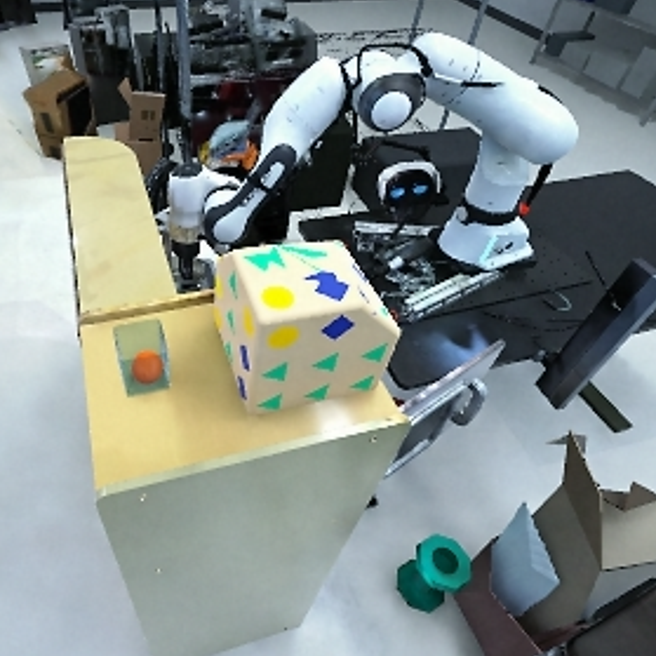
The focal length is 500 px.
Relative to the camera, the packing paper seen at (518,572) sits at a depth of 4.2 ft.
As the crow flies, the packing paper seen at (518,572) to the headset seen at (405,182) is 3.3 ft.
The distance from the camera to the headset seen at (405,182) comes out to 4.7 ft.
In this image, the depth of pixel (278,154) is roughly 3.1 ft.
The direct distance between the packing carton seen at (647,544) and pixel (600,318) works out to 1.5 ft.
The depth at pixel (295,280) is 1.8 ft.
